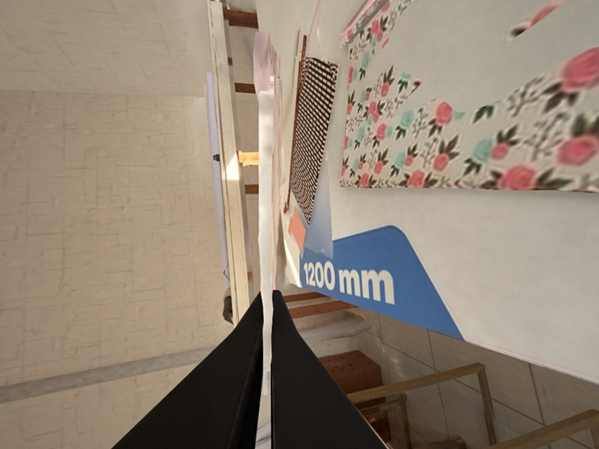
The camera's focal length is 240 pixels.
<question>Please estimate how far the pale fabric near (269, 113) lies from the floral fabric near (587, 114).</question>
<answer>9.8cm</answer>
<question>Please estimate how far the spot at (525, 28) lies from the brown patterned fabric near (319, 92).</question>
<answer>20.2cm</answer>
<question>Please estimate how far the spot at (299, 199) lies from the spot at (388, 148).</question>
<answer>22.1cm</answer>
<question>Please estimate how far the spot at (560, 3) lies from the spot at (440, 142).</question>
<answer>5.5cm</answer>
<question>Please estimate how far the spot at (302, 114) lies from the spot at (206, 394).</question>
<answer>33.6cm</answer>
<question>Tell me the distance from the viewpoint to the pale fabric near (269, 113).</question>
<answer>3.9cm</answer>
